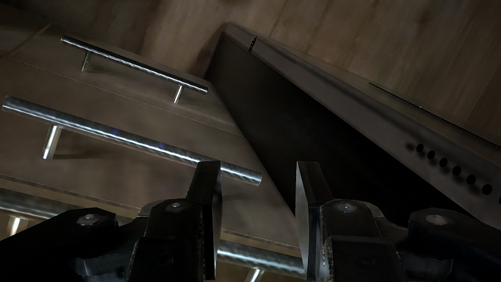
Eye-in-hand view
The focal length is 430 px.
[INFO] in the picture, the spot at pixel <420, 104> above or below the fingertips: above
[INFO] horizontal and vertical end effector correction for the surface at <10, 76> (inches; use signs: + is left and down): [10.0, 0.0]
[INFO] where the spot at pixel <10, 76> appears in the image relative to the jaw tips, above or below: above
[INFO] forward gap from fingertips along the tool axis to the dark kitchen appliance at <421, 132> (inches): 6.2
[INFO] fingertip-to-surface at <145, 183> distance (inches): 9.0
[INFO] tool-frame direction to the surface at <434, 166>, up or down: down
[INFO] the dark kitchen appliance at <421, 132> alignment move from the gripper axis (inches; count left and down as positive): [-4.6, 0.7]
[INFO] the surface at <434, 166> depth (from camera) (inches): 11.1
